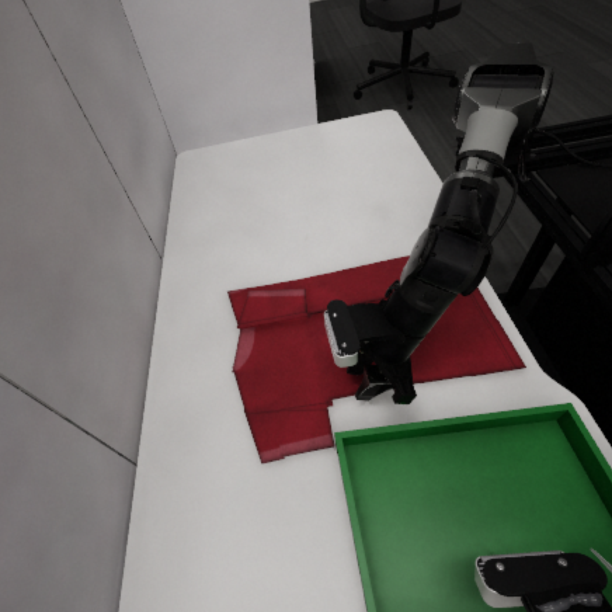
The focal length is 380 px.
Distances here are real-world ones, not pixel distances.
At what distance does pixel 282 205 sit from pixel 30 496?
2.180 feet

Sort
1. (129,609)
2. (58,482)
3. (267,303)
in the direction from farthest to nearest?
(267,303) > (129,609) > (58,482)

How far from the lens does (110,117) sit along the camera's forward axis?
59.9cm

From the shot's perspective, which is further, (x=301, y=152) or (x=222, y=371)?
(x=301, y=152)

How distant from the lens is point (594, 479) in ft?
1.60

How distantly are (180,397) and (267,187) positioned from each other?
519 millimetres

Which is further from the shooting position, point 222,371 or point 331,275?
point 331,275

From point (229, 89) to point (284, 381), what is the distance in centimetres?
73.7

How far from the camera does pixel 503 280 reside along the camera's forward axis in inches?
62.53

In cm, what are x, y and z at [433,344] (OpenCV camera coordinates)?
(18.4, 5.5, 60.4)

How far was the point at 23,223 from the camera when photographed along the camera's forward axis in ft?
1.17

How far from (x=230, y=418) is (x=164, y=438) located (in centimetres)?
10.1

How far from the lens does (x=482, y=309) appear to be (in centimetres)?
63.3

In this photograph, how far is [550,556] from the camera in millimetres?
332

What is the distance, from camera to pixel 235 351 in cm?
62.5

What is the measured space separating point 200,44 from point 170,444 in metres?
0.84

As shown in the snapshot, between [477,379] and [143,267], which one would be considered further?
[143,267]

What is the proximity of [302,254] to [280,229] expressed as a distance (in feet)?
0.29

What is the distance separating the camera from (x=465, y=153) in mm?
440

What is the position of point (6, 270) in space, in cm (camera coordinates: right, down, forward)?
(-28.5, -3.4, 32.7)

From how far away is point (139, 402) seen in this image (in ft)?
1.89

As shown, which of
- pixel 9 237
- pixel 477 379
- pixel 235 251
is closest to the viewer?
pixel 9 237

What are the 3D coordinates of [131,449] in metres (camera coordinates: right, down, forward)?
(-0.252, 0.204, 0.531)
